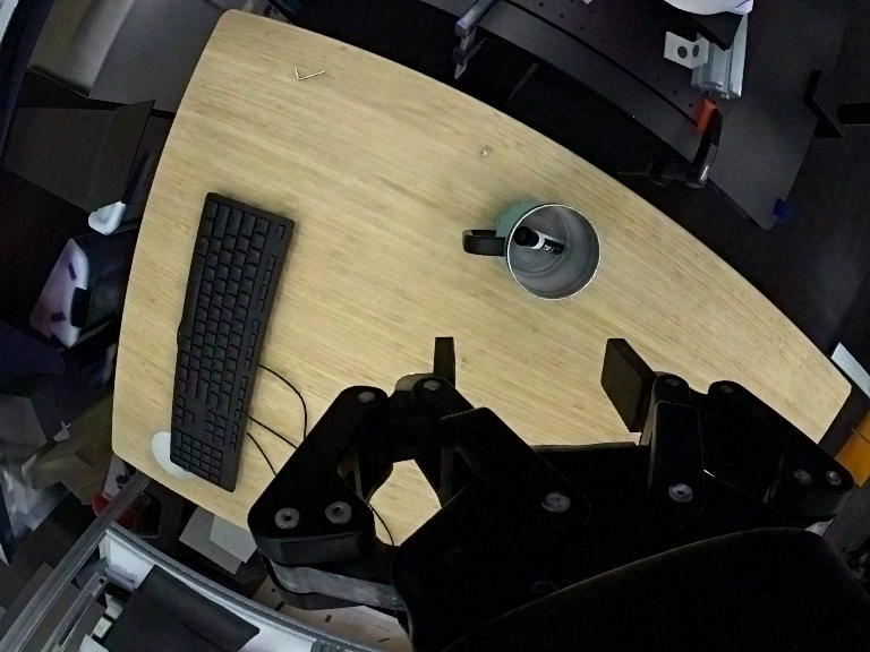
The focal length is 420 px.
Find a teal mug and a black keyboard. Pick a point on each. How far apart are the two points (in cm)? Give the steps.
Teal mug: at (525, 264), depth ≈ 47.4 cm
Black keyboard: at (215, 303), depth ≈ 48.7 cm
Difference across the image ≈ 38.3 cm
Depth difference = 48.7 - 47.4 = 1.3 cm
Total distance = √(difference across the image² + depth difference²) = √(38.3² + 1.3²) = 38.3 cm
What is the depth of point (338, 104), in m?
0.430
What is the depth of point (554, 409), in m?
0.548
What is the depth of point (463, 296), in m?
0.501
